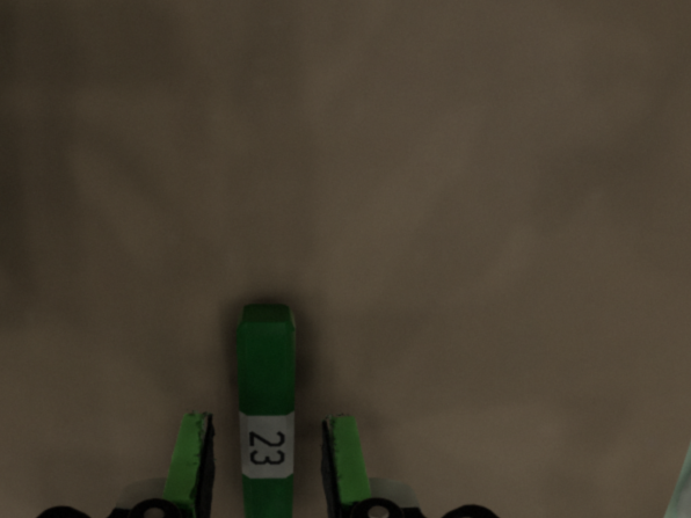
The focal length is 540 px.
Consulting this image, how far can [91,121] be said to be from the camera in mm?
132

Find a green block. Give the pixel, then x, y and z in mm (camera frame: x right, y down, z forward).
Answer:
[273, 410], at (-20, 43, 148)

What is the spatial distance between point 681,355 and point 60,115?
0.770 feet

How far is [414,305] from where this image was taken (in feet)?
0.53

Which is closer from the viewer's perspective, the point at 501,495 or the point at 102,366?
the point at 102,366

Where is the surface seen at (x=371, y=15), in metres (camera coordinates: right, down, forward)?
(0.008, -0.065, 0.134)

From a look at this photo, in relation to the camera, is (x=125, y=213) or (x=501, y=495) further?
(x=501, y=495)

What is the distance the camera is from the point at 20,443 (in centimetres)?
15.9

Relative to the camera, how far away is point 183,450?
0.420 ft

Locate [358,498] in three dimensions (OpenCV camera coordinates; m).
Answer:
(0.004, 0.055, 0.116)

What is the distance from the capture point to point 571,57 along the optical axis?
0.14 meters

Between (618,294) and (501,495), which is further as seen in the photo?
(501,495)

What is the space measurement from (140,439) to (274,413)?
5.3 cm

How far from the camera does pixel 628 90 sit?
15.1 cm

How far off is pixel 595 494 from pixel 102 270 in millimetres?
214

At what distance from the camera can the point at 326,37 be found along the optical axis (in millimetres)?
135

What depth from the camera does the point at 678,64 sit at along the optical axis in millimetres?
150

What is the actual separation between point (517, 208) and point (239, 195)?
0.269 feet
